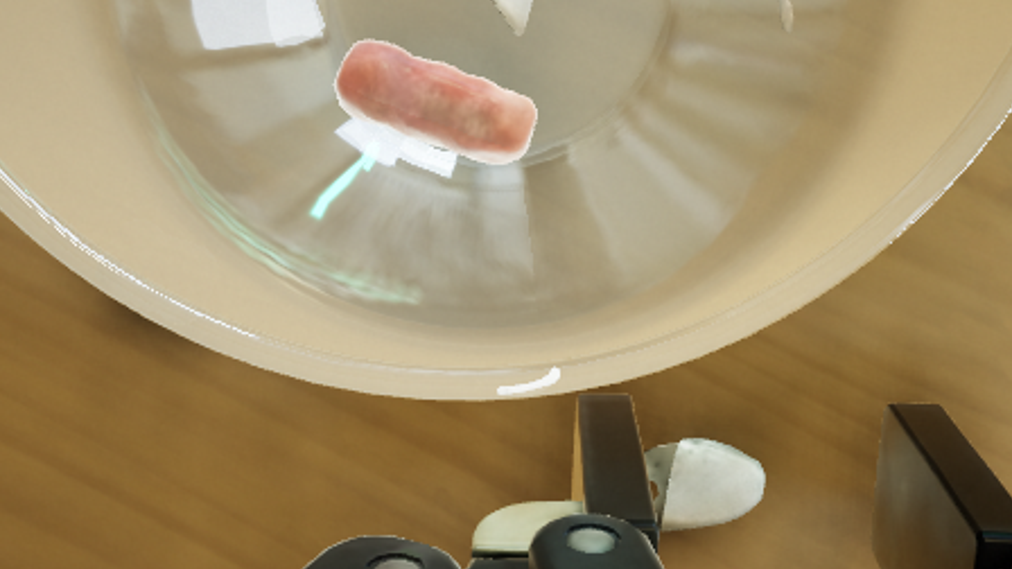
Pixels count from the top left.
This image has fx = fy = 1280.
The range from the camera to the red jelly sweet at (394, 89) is 154 mm.
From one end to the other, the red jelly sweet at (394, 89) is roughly 25 mm.
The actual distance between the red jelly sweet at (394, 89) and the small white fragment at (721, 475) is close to 70 mm.
